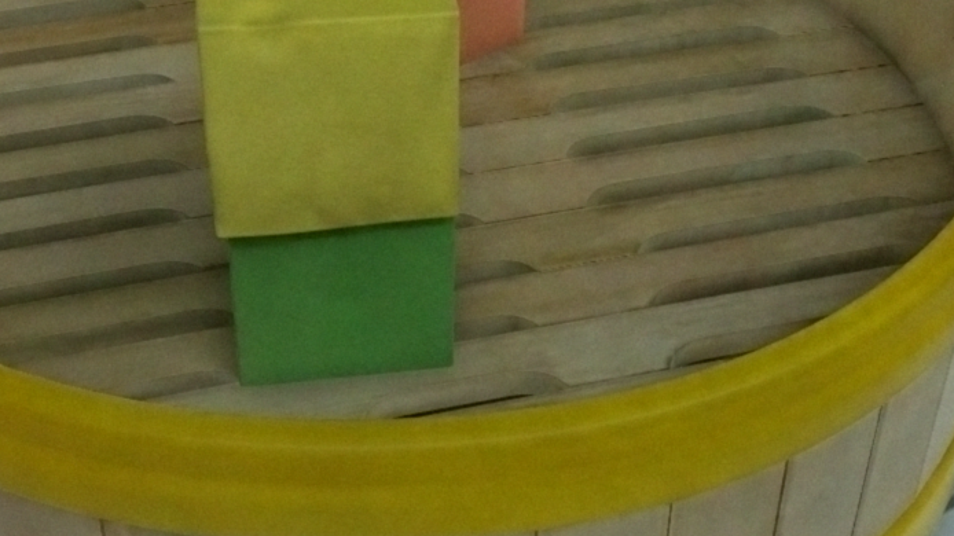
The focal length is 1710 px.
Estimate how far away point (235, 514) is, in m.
0.205
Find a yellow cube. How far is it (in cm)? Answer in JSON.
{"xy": [345, 72], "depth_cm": 22.8}
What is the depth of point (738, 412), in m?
0.212
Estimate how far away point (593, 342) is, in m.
0.272
